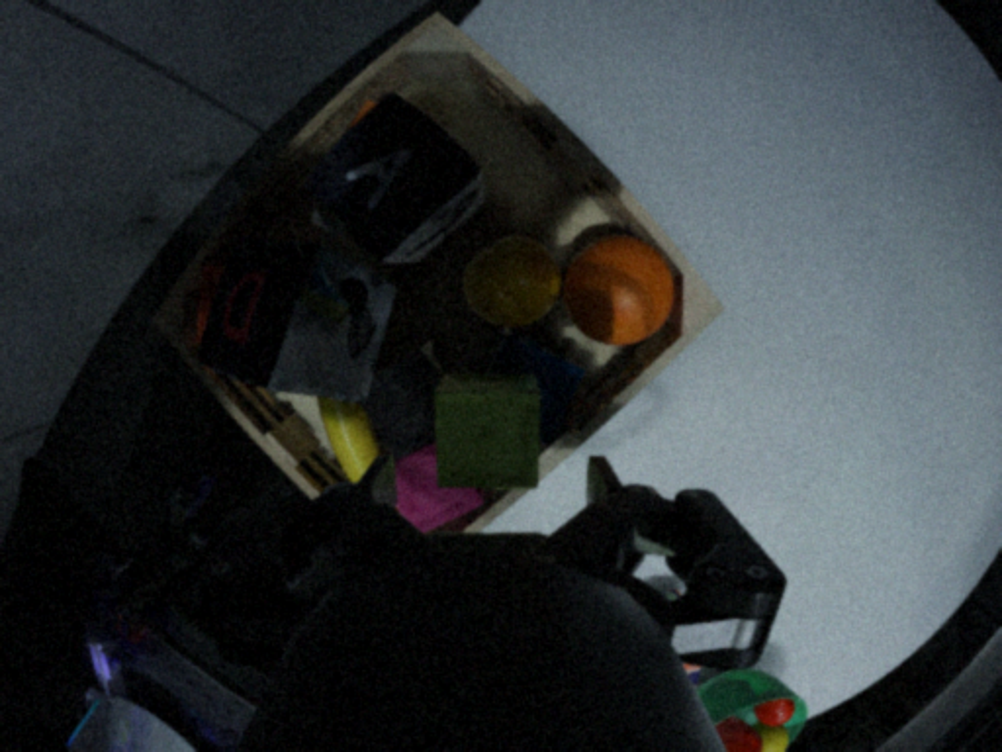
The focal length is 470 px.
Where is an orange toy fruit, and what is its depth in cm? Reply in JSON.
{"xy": [605, 273], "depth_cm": 27.0}
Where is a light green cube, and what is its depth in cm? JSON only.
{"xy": [488, 447], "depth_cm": 24.8}
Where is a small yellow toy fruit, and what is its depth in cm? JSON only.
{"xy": [500, 294], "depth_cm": 28.0}
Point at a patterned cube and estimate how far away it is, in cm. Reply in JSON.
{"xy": [392, 183], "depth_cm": 24.4}
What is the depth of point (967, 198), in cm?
31.6
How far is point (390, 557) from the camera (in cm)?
10.2
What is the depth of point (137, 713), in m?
0.296
